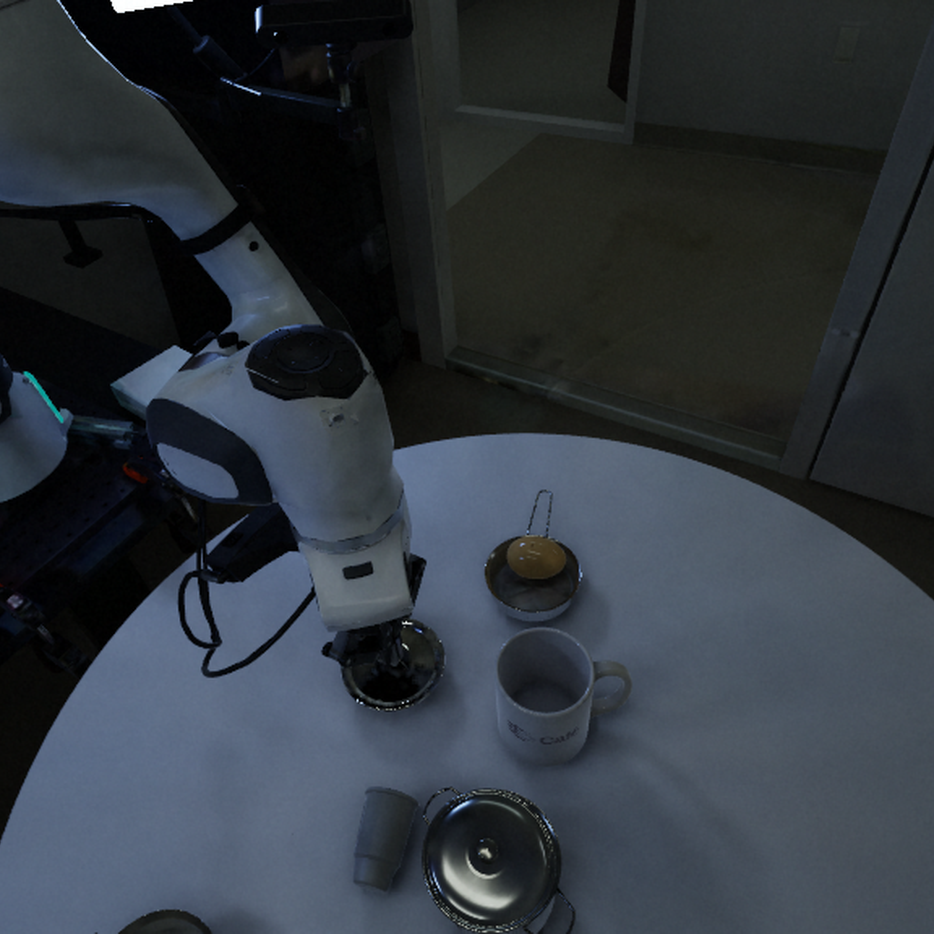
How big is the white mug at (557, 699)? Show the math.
Real size ≈ 10.3 cm
Endpoints: (501, 647), (588, 728)
Size in pixels = √((588 − 501)² + (728 − 647)²) = 119 px
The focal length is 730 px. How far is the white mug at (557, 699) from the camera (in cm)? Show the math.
Depth = focal length × real size ÷ size in pixels = 730 × 10.3 ÷ 119 = 63.2 cm
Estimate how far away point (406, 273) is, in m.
2.104
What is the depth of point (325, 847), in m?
0.610
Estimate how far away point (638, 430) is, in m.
1.991
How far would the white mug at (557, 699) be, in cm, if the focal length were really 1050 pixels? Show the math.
Depth = focal length × real size ÷ size in pixels = 1050 × 10.3 ÷ 119 = 90.9 cm
